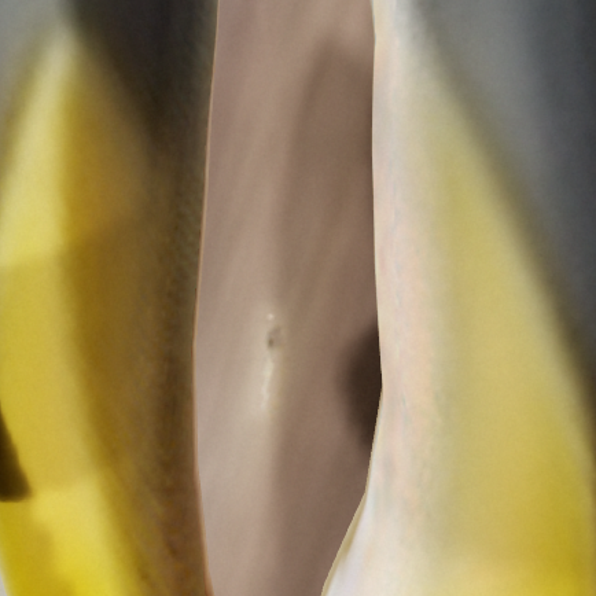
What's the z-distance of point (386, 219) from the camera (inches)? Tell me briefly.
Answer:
Depth: 2.5in.
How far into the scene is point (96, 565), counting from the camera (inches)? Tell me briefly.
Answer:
About 2.7in from the camera.
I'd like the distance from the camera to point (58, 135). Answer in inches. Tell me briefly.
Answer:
I'd estimate 2.5in.
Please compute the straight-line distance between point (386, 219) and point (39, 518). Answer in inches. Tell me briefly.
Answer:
1.5in
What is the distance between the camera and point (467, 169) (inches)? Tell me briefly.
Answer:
I'd estimate 2.3in.
